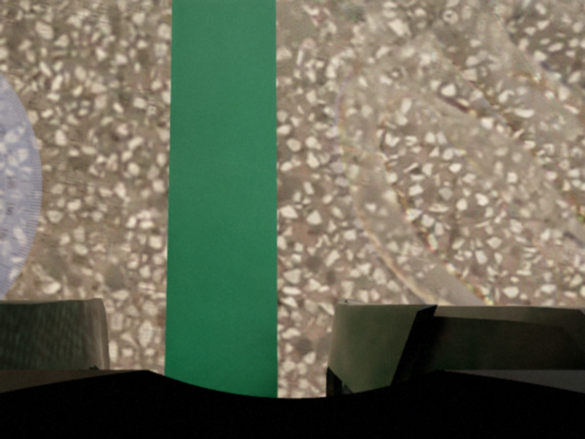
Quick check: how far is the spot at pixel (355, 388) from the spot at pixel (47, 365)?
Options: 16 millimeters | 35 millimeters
35 millimeters
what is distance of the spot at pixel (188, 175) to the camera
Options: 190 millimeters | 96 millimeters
96 millimeters
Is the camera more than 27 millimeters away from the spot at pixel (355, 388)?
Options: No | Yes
Yes
